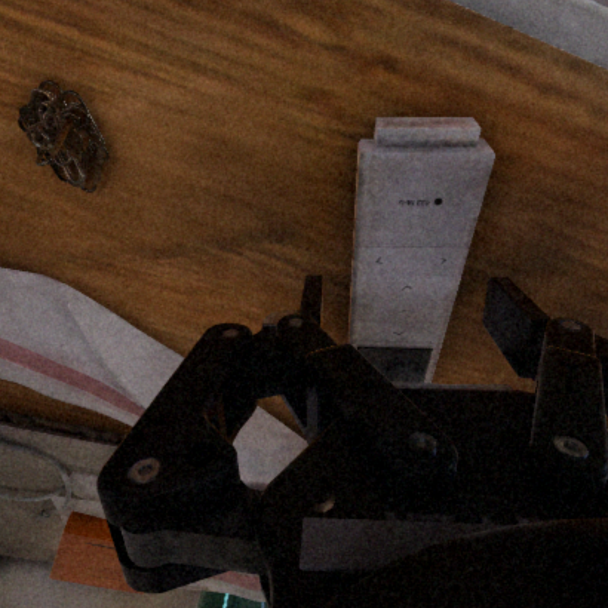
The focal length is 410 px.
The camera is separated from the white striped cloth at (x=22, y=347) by 8.5 in.
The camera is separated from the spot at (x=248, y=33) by 4.6 in.
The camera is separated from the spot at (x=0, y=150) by 5.8 in.
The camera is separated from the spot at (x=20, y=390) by 10.3 in.
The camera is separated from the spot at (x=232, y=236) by 6.6 in.
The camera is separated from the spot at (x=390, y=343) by 7.4 in.
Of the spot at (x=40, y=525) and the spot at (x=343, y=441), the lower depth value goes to the spot at (x=343, y=441).
